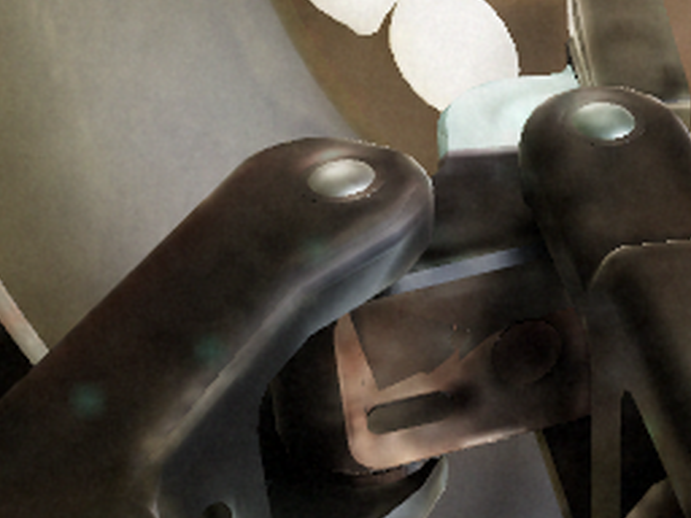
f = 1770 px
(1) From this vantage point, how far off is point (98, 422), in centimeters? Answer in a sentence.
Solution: Seen from the camera, point (98, 422) lies at a depth of 9.9 centimeters.
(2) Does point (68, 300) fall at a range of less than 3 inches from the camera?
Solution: No
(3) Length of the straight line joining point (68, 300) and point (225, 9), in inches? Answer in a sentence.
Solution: distance from point (68, 300) to point (225, 9) is roughly 1.5 inches
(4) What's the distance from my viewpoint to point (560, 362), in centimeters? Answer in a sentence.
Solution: Point (560, 362) appears at a camera distance of 12.6 centimeters.
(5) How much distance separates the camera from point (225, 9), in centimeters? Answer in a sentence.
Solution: Seen from the camera, point (225, 9) lies at a depth of 19.2 centimeters.
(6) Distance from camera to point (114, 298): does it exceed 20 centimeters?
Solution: No
